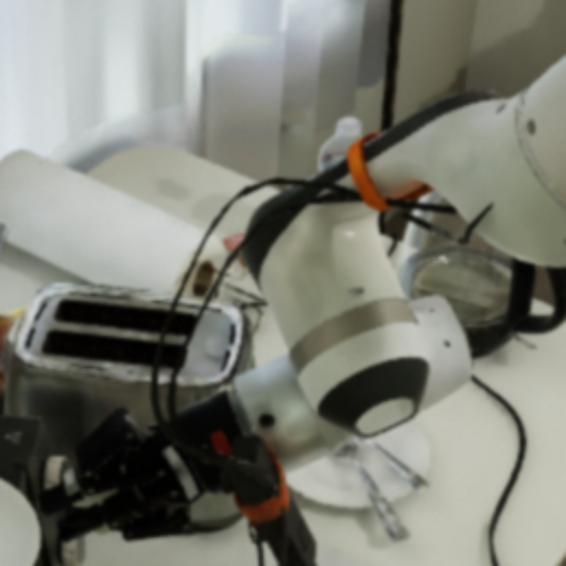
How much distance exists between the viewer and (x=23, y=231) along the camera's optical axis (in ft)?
6.029

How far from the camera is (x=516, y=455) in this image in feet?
5.469

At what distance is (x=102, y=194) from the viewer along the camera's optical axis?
5.970ft

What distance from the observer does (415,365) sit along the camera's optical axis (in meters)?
1.120

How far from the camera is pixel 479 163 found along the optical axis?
0.975m

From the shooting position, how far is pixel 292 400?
1.200 meters

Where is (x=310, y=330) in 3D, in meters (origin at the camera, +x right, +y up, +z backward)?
(0.019, -0.034, -1.124)

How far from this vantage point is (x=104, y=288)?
1.561 m

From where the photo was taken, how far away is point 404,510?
5.227 ft

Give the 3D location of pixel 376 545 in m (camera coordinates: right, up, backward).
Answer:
(0.093, -0.260, -1.552)

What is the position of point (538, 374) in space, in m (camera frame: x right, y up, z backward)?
(0.287, -0.102, -1.775)

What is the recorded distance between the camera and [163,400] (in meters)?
1.456
